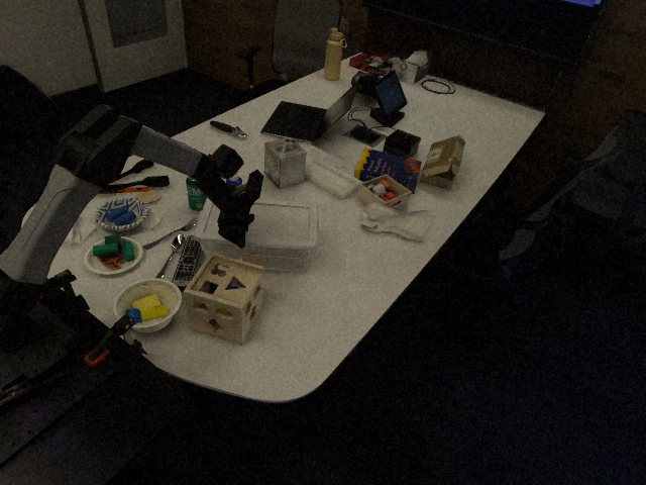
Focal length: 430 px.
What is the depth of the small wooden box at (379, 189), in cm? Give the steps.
Actual size ≈ 18.3 cm
Endpoints: (359, 187), (410, 194)
Size in the image = √((410 − 359)² + (194 − 187)²) = 51 px
Depth = focal length × actual size ÷ size in the image = 430 × 18.3 ÷ 51 = 154.3 cm
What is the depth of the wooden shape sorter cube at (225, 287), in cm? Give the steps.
Actual size ≈ 19.6 cm
Endpoints: (211, 336), (234, 258)
Size in the image = √((234 − 211)² + (336 − 258)²) = 81 px
Depth = focal length × actual size ÷ size in the image = 430 × 19.6 ÷ 81 = 104.0 cm
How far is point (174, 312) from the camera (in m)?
1.020
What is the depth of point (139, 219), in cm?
128.8
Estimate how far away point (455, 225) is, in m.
1.510
